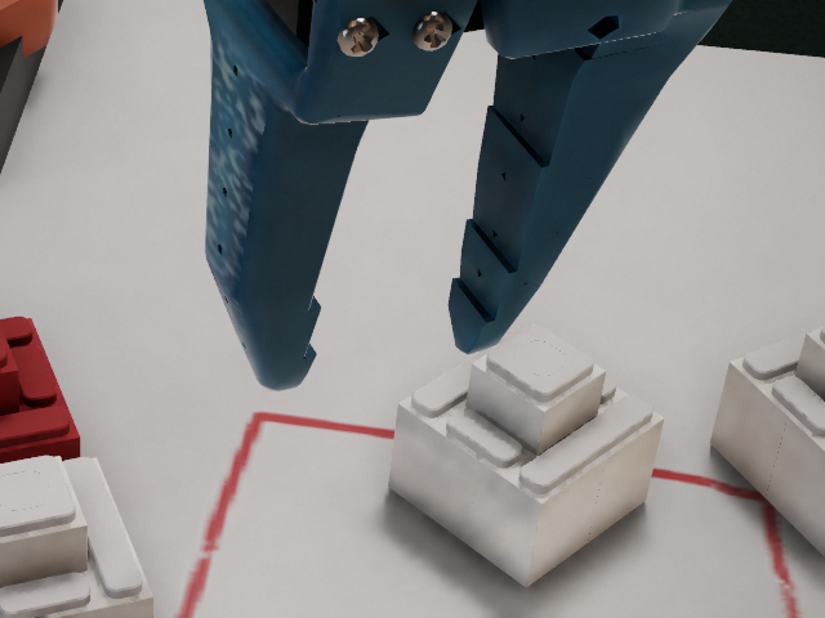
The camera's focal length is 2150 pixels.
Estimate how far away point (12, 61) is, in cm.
43.6
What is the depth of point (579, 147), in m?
0.30
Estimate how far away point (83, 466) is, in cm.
33.9
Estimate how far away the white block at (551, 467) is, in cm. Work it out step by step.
True size ≈ 4.0 cm
Edge pixels: (433, 381), (620, 518)
Size in the image = √((620 - 433)² + (518 - 381)²) = 232 px
Depth = focal length × true size / size in the image = 2150 × 4.0 / 232 = 37.1 cm
